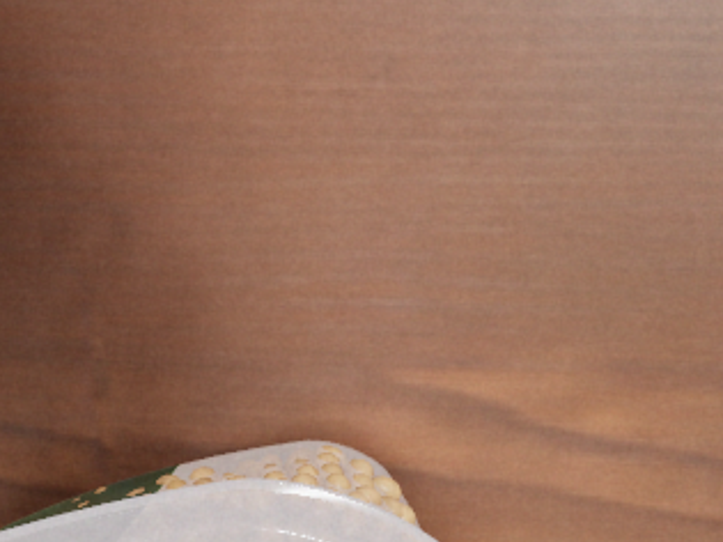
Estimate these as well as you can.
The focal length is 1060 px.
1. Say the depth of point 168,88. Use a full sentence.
The camera depth at point 168,88 is 0.226 m.
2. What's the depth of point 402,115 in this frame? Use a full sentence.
The camera depth at point 402,115 is 0.225 m.
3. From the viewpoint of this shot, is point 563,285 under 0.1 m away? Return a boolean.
false
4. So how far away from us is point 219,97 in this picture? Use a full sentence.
The distance between the lens and point 219,97 is 0.226 m.
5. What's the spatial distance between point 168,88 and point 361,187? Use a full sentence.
Taking depth into account, point 168,88 and point 361,187 are 0.045 m apart.
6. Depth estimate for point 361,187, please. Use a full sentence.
Point 361,187 is at a depth of 0.228 m.
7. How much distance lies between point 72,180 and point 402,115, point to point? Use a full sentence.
Point 402,115 lies at a distance from point 72,180 of about 0.073 m.
